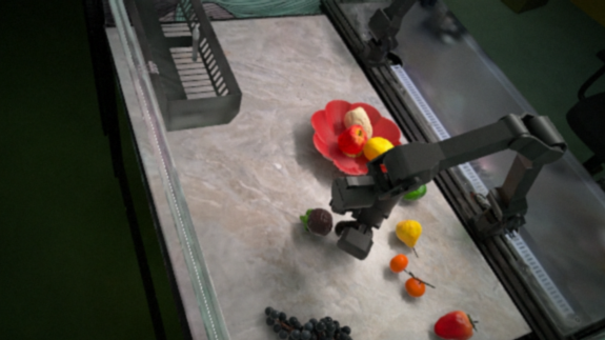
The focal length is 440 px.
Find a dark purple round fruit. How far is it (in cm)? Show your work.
Position in the image: (320, 225)
Endpoints: (303, 222), (332, 222)
Size in the image = 332 - 303 = 29 px
Real size ≈ 6.4 cm
Distance from the camera = focal length · real size / size in the image = 440 · 6.4 / 29 = 97.1 cm
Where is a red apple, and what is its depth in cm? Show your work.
Position in the image: (354, 144)
Endpoints: (342, 151), (363, 129)
Size in the image = √((363 - 342)² + (151 - 129)²) = 30 px
Real size ≈ 7.6 cm
Distance from the camera = focal length · real size / size in the image = 440 · 7.6 / 30 = 111.5 cm
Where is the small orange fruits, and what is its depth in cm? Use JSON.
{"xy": [399, 266], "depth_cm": 95.2}
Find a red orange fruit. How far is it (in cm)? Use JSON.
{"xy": [451, 331], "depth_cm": 89.4}
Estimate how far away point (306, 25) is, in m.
1.421
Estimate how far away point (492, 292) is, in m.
1.010
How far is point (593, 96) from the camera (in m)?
2.060
